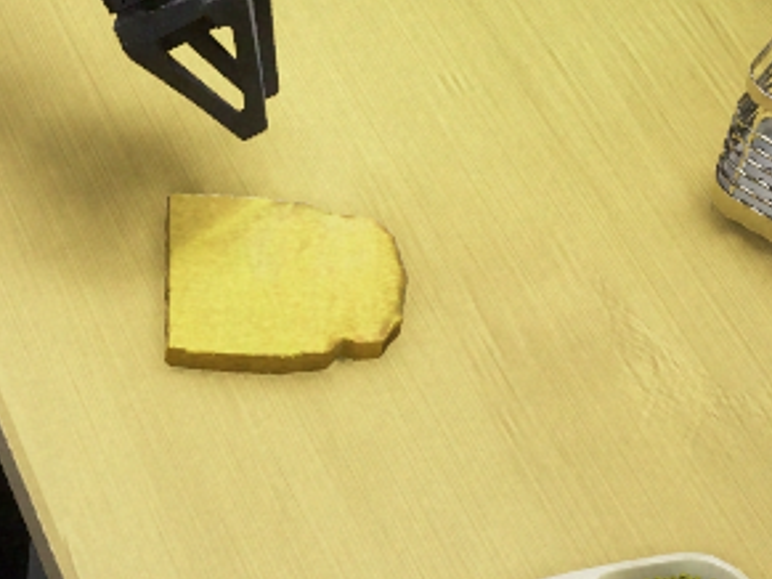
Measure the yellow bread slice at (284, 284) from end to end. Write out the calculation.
True size ≈ 12.6 cm
Edges: (165, 284), (405, 284)
Size in pixels = 405 - 165 = 240 px
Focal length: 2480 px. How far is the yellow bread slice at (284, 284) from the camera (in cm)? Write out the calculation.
Distance from the camera = focal length × true size / size in pixels = 2480 × 12.6 / 240 = 130.2 cm
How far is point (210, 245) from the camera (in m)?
1.30
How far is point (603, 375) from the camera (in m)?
1.29
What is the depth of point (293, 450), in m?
1.24
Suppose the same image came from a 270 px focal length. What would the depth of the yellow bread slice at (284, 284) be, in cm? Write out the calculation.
Distance from the camera = focal length × true size / size in pixels = 270 × 12.6 / 240 = 14.2 cm
